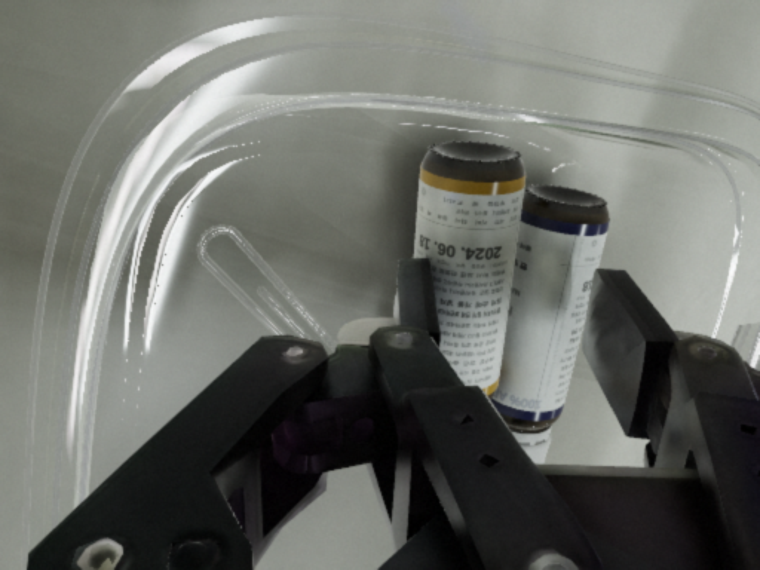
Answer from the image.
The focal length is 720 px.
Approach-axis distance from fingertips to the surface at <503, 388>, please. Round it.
~1cm
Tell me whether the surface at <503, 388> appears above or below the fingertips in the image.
below
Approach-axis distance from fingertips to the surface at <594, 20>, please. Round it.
~4cm
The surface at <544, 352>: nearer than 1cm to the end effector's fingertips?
no
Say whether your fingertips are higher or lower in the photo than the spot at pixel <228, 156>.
lower
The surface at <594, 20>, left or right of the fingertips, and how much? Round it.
right by 3cm
